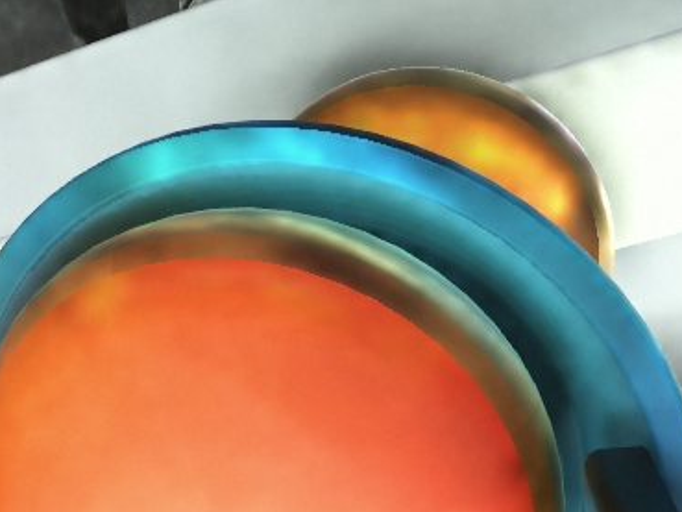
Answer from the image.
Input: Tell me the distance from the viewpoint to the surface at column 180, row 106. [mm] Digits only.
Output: 269
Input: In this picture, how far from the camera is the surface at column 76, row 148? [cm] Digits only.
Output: 27.7
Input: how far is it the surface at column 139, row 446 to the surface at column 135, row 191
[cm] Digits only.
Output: 3.0
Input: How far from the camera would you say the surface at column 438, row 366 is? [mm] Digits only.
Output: 154
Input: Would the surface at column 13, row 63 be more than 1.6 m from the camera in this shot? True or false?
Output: false
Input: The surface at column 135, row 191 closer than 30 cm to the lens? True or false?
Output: true
